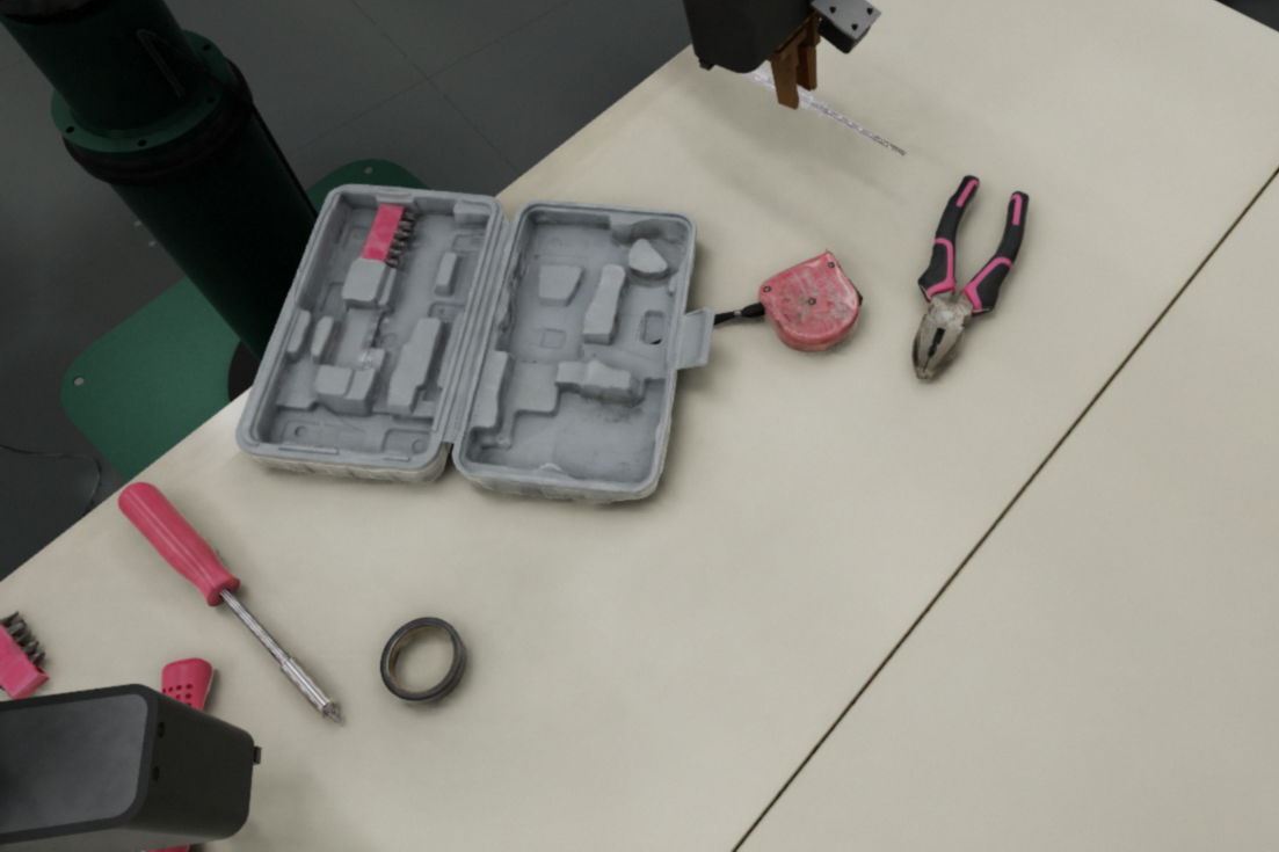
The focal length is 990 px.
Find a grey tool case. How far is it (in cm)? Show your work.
Location: (567, 357)
Edge pixels: (278, 319), (706, 364)
Apparent span = sqrt((706 - 278)^2 + (364 - 319)^2) = 430 px
Physical span ≈ 26.4 cm
Distance = focal length * physical span / apparent span = 990 * 26.4 / 430 = 60.8 cm
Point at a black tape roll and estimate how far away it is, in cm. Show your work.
Location: (421, 698)
Edge pixels: (395, 632), (453, 690)
Apparent span = sqrt((453 - 395)^2 + (690 - 632)^2) = 82 px
Physical span ≈ 4.3 cm
Distance = focal length * physical span / apparent span = 990 * 4.3 / 82 = 51.9 cm
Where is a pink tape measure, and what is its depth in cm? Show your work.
Location: (809, 320)
Edge pixels: (766, 279), (816, 352)
Apparent span = sqrt((816 - 766)^2 + (352 - 279)^2) = 88 px
Physical span ≈ 5.7 cm
Distance = focal length * physical span / apparent span = 990 * 5.7 / 88 = 64.1 cm
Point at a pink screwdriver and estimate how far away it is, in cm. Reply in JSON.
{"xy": [154, 503], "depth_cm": 54.4}
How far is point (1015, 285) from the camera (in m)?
0.646
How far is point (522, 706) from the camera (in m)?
0.517
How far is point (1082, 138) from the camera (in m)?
0.707
